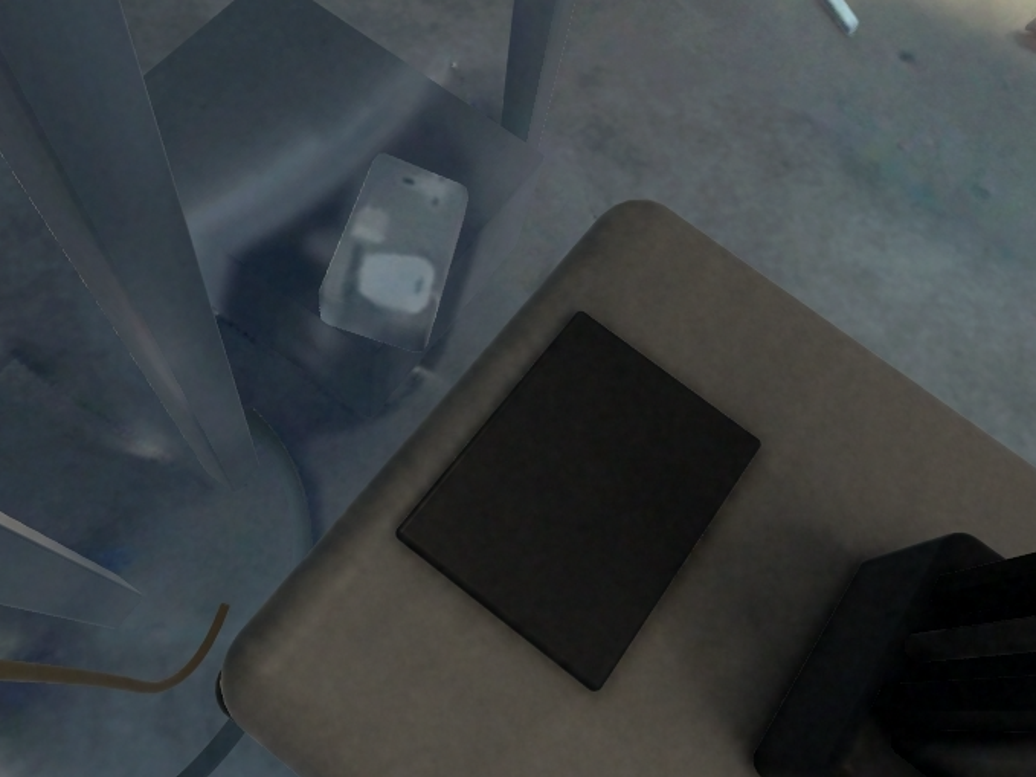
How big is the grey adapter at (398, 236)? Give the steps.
Actual size ≈ 13.3 cm
Opposite edges: (366, 337), (421, 167)
Size in pixels = sqrt((421 - 366)^2 + (337 - 167)^2) = 179 px
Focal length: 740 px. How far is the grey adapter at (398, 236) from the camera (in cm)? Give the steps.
Distance = focal length * actual size / size in pixels = 740 * 13.3 / 179 = 55.0 cm
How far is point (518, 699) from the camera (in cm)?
41.7
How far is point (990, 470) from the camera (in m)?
0.499
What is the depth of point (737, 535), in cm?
46.3
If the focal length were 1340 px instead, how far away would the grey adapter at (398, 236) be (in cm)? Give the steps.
Distance = focal length * actual size / size in pixels = 1340 * 13.3 / 179 = 99.6 cm
